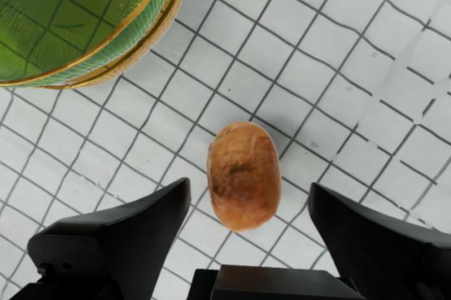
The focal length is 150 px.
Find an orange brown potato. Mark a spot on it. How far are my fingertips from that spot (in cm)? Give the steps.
Where the fingertips would meet: at (249, 189), depth ≈ 11.6 cm
Orange brown potato: at (239, 148), depth ≈ 9.3 cm
Forward = object depth − fingertip depth = 9.3 − 11.6 = -2.3 cm
Right of the fingertips ≈ -0.8 cm
Down from the fingertips ≈ -3.0 cm
Total distance = √(forward² + right² + down²) = √((-2.3)² + (-0.8)² + (-3.0)²) = 3.9 cm
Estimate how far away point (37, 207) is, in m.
0.170
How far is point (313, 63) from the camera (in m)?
0.146
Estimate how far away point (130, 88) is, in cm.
15.6
